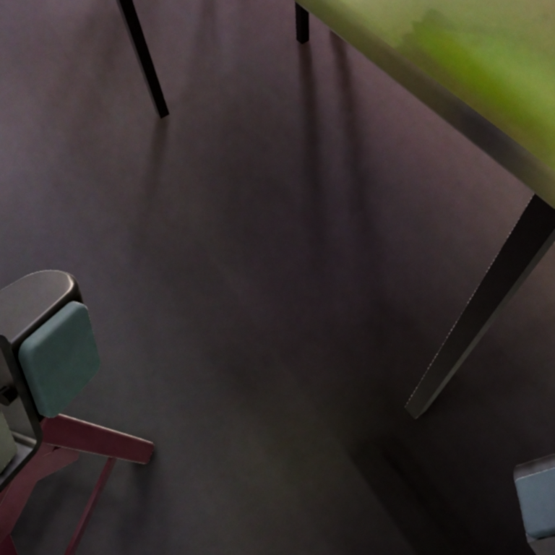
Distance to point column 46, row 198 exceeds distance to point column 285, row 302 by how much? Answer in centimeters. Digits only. 19.0
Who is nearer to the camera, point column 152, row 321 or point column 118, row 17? point column 152, row 321
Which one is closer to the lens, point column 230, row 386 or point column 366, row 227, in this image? point column 230, row 386
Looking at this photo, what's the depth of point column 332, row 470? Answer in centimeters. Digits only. 97.8
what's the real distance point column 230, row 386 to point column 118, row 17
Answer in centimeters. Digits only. 133.0
